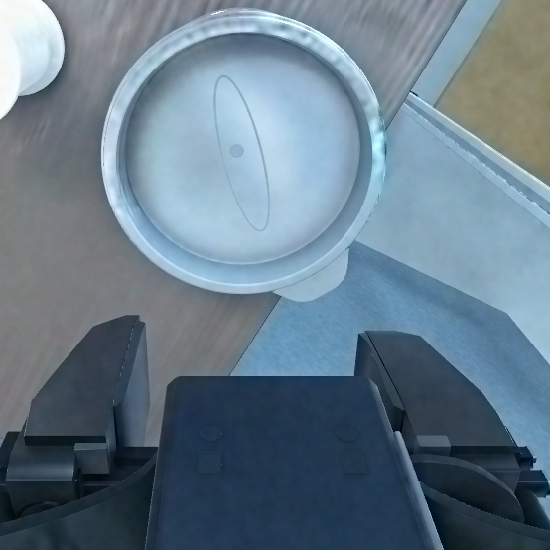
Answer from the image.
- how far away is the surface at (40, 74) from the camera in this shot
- 7.4 inches
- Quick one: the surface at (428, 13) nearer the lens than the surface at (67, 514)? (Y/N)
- N
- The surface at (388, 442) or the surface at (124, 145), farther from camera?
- the surface at (124, 145)
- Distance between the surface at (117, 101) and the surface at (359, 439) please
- 4.1 inches
